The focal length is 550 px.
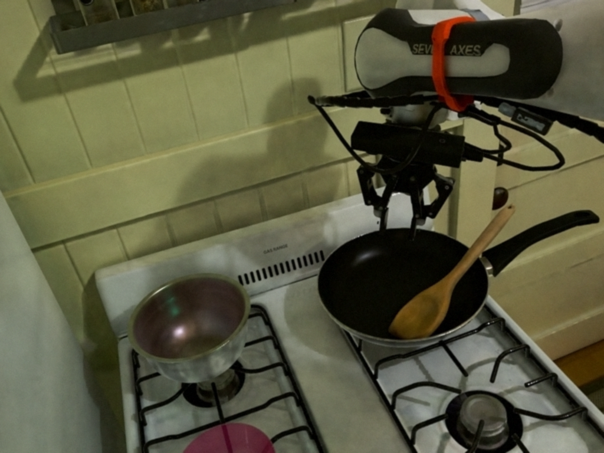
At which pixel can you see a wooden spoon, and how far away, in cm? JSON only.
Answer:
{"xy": [430, 306], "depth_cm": 84.1}

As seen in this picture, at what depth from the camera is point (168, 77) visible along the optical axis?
0.811 m

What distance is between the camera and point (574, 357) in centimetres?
189.3

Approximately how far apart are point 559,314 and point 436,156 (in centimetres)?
134.3

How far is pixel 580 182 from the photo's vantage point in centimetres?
146.2

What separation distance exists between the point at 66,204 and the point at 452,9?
606 millimetres

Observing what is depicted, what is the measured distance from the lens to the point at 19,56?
2.386 ft

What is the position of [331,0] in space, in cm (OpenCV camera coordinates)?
(4.4, -34.2, 83.7)

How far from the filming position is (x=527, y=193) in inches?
55.51

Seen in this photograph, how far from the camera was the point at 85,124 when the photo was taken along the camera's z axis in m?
0.804

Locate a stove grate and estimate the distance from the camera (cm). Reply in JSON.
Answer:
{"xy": [407, 440], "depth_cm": 71.8}

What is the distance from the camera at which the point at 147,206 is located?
89.0 cm

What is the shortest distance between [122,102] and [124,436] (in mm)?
623

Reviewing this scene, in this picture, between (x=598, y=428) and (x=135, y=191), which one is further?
(x=135, y=191)

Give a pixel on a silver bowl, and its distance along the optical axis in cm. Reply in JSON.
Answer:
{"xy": [186, 349], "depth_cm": 85.9}

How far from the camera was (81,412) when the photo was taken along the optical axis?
794mm

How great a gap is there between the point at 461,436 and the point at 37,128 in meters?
0.730

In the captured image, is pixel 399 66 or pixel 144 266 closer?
pixel 399 66

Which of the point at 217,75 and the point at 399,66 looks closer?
the point at 399,66

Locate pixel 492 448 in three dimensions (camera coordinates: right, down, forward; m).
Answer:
(0.254, 0.296, 0.738)
